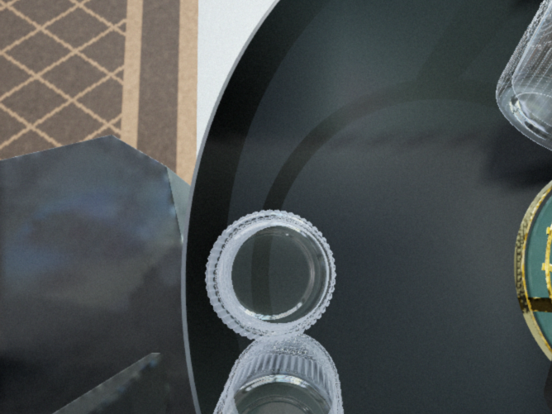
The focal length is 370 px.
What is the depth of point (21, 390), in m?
0.436
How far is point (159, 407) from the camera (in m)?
0.091
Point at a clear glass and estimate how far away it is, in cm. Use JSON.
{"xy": [268, 301], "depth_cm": 18.7}
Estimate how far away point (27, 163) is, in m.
0.484
